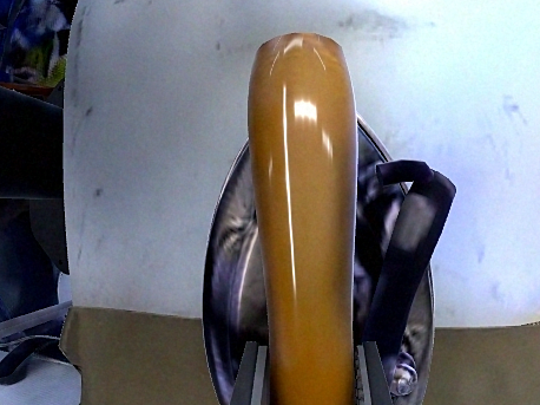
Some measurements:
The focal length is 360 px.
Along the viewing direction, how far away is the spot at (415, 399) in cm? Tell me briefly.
Maybe 16.9 cm.

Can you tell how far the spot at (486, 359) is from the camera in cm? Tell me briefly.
Around 22.6 cm.

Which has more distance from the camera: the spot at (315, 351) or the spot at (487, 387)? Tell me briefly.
the spot at (487, 387)

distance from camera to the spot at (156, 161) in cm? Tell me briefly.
27.7 cm or so.

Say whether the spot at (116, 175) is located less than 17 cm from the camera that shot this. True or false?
False.

